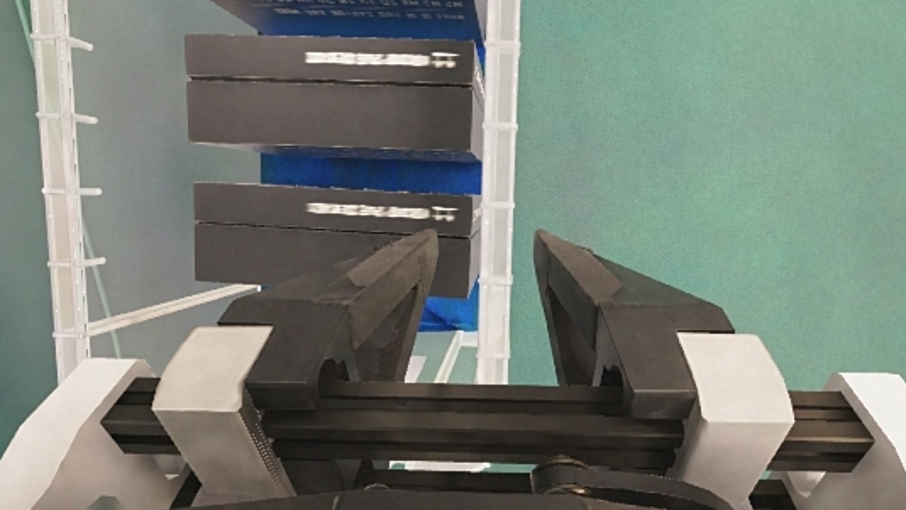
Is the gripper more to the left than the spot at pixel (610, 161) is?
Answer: Yep
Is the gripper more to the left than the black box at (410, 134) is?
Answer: Nope
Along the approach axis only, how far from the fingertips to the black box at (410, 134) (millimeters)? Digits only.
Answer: 83
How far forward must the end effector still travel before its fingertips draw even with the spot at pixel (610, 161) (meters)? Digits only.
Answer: 0.179
